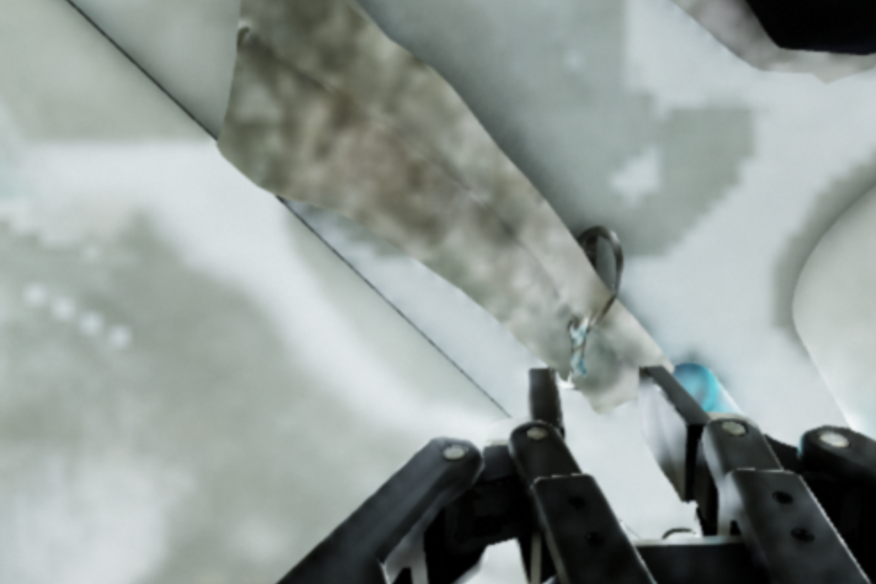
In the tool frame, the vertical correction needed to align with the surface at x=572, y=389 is 3 centimetres down.
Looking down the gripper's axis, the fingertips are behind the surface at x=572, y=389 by 6 centimetres.
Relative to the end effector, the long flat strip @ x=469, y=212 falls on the left.
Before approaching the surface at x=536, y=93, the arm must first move 2 centimetres to the left and 9 centimetres up.
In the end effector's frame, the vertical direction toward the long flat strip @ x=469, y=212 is up.
